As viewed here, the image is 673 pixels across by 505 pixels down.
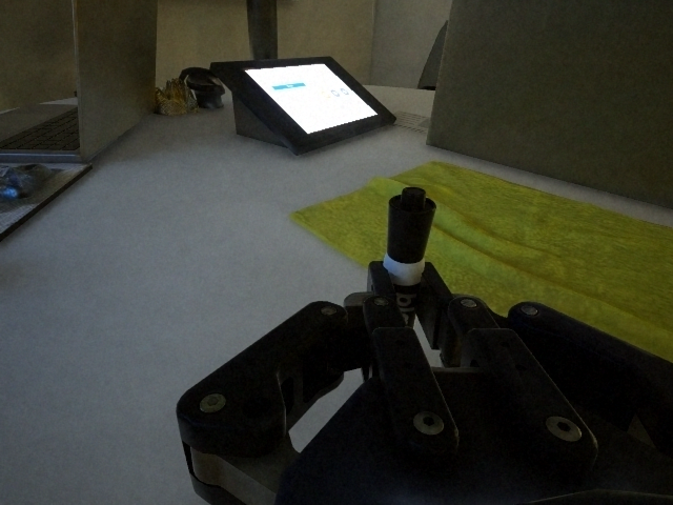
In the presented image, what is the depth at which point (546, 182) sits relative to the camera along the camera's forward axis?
51.1cm

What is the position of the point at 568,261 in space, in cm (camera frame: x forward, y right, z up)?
(32.9, 20.2, -0.8)

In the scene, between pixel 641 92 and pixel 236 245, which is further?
pixel 641 92

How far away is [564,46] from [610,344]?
1.643ft

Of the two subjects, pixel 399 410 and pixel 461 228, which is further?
pixel 461 228

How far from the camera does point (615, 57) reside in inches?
17.25

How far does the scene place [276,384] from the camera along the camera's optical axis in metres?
0.09

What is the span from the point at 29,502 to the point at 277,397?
5.91 inches

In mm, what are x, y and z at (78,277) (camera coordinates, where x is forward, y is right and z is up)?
(284, -194, -19)

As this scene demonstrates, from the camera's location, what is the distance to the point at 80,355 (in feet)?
0.72

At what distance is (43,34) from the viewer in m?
1.48

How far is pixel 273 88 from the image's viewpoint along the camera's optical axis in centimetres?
61.0

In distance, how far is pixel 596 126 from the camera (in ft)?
1.55

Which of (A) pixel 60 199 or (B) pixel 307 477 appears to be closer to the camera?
(B) pixel 307 477

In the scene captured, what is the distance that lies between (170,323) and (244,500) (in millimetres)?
190

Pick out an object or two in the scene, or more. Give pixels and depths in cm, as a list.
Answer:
- silver laptop [88, 128]: 46.4 cm
- small golden-brown clutter [178, 94]: 75.8 cm
- black tablet [313, 92]: 66.2 cm

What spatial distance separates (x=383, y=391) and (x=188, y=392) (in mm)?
44

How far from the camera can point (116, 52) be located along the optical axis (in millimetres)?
508
